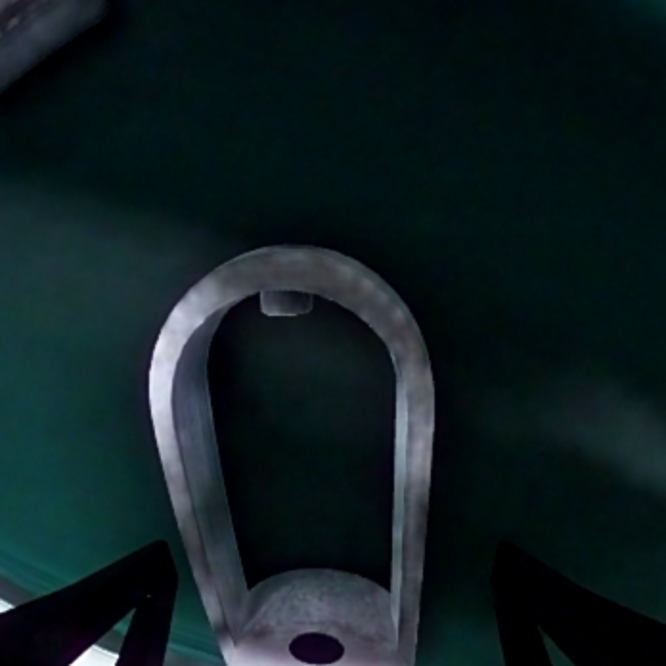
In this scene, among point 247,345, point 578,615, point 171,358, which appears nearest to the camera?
point 578,615

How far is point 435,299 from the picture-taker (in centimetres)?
9.1

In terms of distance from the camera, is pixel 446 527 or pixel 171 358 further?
pixel 446 527

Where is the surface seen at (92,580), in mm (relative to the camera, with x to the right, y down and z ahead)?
(-49, 45, 69)

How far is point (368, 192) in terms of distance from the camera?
0.086m

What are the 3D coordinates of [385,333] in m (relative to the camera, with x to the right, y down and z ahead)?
(0.008, 0.000, 0.071)

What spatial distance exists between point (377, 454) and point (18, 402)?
100mm

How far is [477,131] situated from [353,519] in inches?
3.73

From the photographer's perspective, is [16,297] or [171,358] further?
[16,297]

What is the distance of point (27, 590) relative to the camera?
0.122m

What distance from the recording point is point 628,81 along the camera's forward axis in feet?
0.246

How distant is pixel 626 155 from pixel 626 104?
0.042 ft

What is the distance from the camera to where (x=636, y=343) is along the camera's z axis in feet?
0.292

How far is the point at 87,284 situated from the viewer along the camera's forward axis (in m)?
0.094

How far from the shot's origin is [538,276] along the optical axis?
8.8 cm

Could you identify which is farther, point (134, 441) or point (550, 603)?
point (134, 441)

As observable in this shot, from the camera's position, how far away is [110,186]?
0.088 metres

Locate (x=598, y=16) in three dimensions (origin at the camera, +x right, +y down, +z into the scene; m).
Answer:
(0.055, -0.077, 0.072)

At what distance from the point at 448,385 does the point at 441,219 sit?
0.118ft

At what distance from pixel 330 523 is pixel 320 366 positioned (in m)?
0.042

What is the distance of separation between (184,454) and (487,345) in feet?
0.218

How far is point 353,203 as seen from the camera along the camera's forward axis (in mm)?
87

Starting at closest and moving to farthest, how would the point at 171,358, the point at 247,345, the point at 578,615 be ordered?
the point at 578,615 → the point at 171,358 → the point at 247,345
